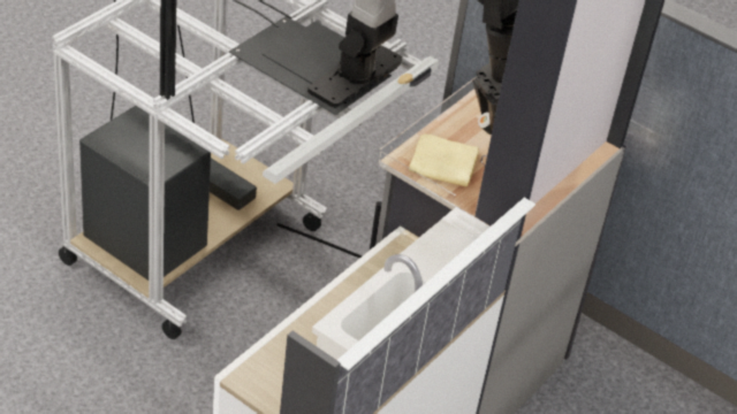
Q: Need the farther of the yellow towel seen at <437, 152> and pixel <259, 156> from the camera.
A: Pixel <259, 156>.
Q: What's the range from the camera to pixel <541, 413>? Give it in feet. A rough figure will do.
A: 10 feet.
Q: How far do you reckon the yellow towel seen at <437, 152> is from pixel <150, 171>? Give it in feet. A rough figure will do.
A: 2 feet.
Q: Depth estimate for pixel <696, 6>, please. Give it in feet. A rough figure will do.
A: 13 feet.
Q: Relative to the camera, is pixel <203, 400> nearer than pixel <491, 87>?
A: No.
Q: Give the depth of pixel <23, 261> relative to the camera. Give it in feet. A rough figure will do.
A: 10 feet.
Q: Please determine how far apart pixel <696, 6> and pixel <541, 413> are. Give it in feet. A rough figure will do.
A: 5 feet.
